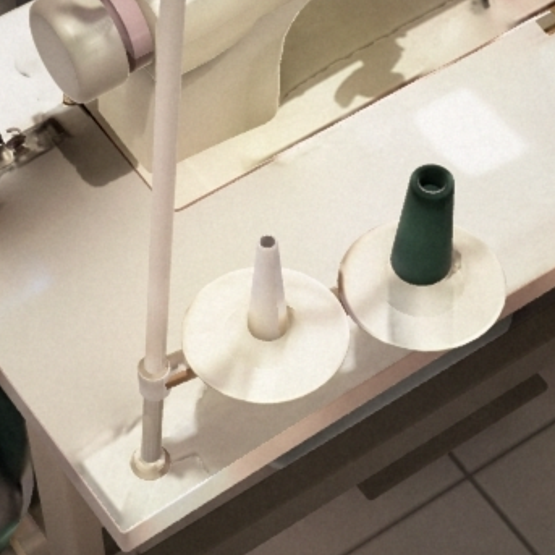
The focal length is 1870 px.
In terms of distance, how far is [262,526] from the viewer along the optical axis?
209.1 cm

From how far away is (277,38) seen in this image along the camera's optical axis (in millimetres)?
1677

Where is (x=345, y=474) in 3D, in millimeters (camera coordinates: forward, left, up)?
(2127, -77, -224)

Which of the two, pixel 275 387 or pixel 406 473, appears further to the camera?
pixel 406 473

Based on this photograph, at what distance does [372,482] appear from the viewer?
2.326 metres

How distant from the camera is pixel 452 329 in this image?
1.460 metres

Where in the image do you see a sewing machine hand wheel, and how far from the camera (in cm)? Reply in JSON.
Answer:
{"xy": [83, 28], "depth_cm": 154.4}

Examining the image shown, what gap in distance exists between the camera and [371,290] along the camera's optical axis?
4.868ft

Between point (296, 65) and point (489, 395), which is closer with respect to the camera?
point (296, 65)

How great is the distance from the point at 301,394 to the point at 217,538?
681 millimetres

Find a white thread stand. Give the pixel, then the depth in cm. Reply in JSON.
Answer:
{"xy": [421, 309], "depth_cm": 147.2}

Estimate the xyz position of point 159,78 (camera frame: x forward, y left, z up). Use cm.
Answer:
(119.4, 7.5, 12.7)

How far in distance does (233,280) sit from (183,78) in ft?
0.799

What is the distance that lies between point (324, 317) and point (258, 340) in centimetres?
5.6

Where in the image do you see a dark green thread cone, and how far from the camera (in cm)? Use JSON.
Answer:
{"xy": [427, 230], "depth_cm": 142.8}

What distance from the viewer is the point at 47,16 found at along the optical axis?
5.086 ft

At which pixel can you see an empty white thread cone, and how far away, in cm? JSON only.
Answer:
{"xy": [267, 309], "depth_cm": 141.4}

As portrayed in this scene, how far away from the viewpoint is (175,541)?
205.3 centimetres

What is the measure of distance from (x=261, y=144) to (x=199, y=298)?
313 mm

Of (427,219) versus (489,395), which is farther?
(489,395)

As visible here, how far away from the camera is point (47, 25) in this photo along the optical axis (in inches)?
61.29
